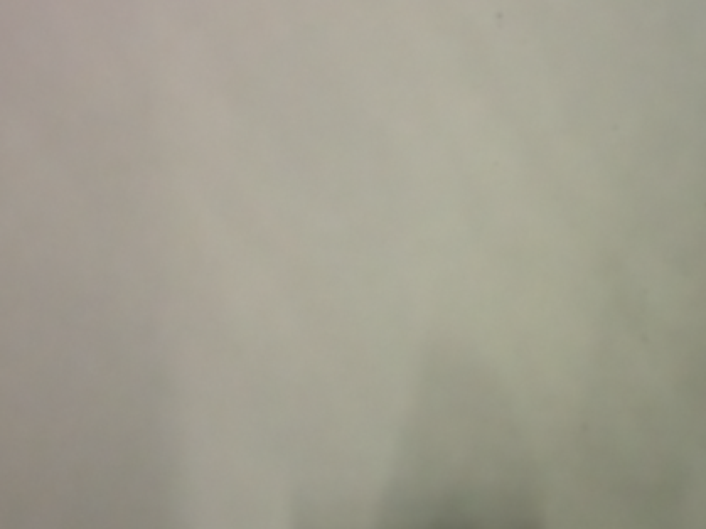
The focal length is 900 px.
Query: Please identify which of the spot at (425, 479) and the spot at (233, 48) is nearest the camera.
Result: the spot at (425, 479)
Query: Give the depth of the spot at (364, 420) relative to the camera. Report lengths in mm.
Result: 172 millimeters
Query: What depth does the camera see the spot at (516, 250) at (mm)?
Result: 184 millimeters
